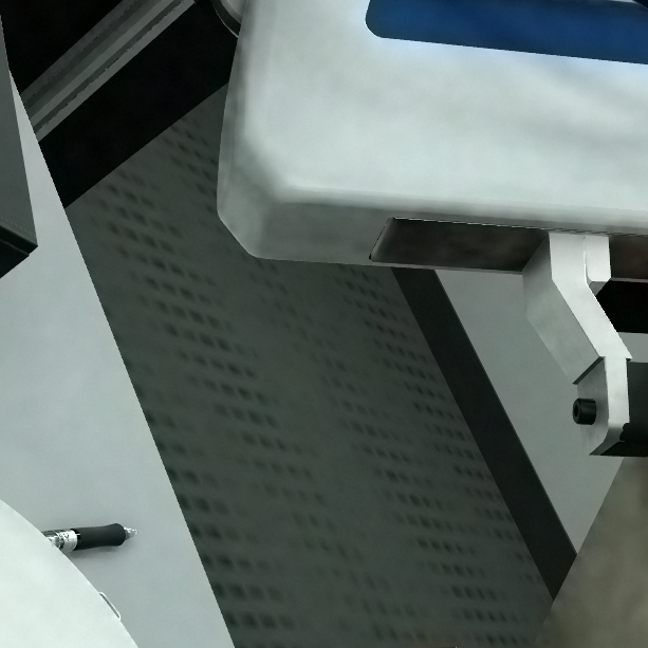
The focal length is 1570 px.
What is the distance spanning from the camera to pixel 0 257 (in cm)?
74.4

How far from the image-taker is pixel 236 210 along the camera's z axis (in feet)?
1.12

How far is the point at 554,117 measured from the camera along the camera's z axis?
0.34m

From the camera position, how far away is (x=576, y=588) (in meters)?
0.39

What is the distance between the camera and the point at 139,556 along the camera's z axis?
0.87 metres

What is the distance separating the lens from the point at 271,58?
33.7 cm

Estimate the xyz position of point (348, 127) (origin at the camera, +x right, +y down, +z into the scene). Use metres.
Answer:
(0.005, -0.041, 0.335)

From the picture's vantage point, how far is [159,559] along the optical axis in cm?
88.1

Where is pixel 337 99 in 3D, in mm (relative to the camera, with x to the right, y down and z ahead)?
(3, -47, 337)

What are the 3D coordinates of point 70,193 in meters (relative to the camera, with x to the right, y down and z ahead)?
(-0.217, -0.111, 1.390)

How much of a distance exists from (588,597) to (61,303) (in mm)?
630

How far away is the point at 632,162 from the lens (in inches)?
13.57

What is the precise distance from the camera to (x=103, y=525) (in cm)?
86.0
